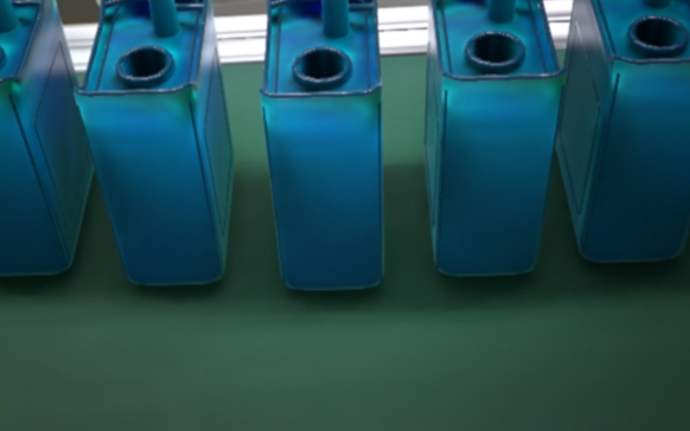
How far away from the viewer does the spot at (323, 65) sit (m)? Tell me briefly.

Roughly 0.44 m.

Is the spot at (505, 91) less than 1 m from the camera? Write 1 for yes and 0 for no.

1

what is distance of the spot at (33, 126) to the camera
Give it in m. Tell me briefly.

Close to 0.44 m.

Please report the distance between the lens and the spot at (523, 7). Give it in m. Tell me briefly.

Around 0.46 m.

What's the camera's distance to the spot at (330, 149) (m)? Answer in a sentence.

The spot at (330, 149) sits about 0.42 m away.

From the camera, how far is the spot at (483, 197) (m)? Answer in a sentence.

That's 0.45 m.

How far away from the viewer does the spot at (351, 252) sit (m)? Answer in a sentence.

It's about 0.46 m away.

